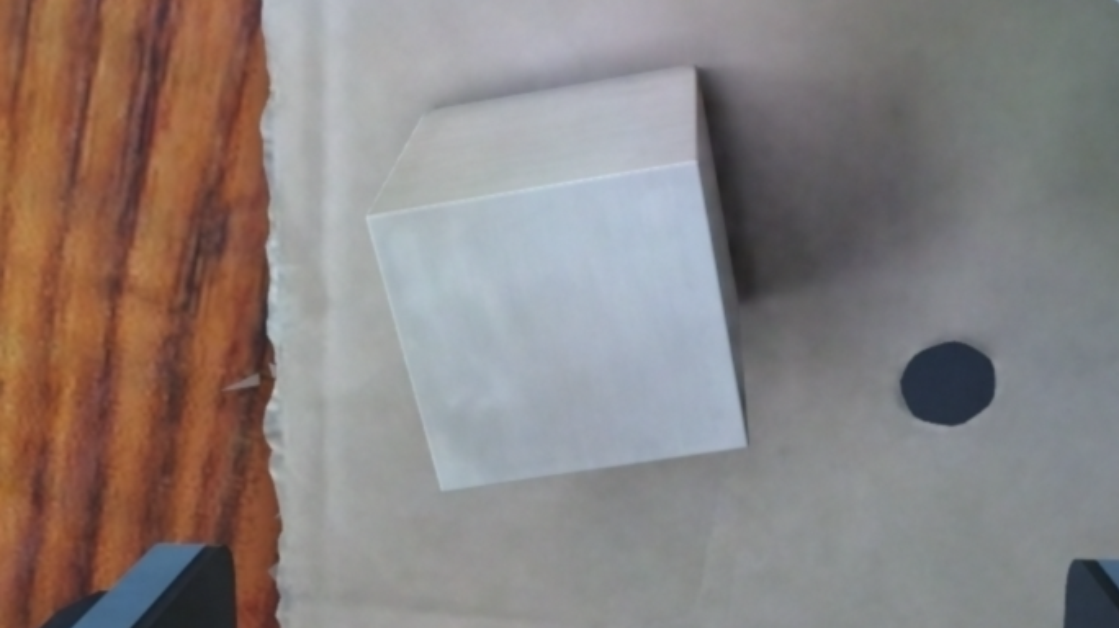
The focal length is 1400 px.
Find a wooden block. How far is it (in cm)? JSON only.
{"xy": [491, 213], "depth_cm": 24.4}
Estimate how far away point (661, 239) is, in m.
0.245
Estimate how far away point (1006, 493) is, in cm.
33.2
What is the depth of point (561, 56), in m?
0.297
